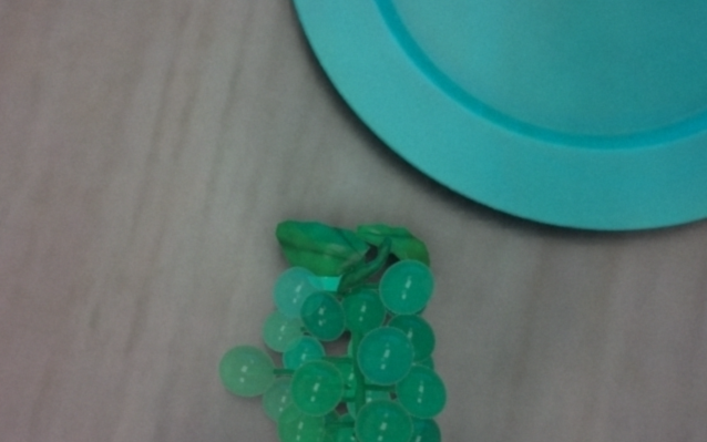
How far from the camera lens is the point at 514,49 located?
20.1 cm

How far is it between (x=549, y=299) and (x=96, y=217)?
180 mm

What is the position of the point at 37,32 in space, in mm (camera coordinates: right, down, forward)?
(-131, -78, 203)

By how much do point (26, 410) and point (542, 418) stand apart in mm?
197

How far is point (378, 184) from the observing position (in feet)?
0.665

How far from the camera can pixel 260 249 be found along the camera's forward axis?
19.9 centimetres

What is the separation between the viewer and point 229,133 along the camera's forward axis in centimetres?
20.3

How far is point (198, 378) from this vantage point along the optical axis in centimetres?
19.5

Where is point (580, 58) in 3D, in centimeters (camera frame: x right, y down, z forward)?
(8.9, -6.4, 20.1)

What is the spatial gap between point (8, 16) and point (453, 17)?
18.4 cm

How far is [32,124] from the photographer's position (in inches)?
7.89

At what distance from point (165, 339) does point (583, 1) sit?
0.211 m

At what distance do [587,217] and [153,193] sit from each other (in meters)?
0.166

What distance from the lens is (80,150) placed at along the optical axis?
20.0 centimetres

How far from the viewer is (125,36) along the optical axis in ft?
0.670

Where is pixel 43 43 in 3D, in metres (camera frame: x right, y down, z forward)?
(-0.128, -0.073, 0.203)

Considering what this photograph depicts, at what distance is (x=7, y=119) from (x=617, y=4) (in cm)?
24.9

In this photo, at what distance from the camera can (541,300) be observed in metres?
0.201
